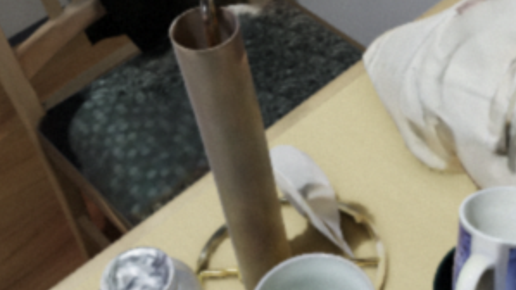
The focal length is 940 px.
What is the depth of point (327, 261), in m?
0.69
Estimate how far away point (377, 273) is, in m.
0.81
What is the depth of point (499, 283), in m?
0.65
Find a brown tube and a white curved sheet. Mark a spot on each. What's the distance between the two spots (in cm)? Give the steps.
Brown tube: at (216, 102), depth ~ 63.2 cm
White curved sheet: at (294, 170), depth ~ 83.8 cm
Gap across the image ~ 7.1 cm
Depth gap = 83.8 - 63.2 = 20.6 cm
Distance = sqrt(gap across the image**2 + depth gap**2) = sqrt(7.1**2 + 20.6**2) = 21.8 cm
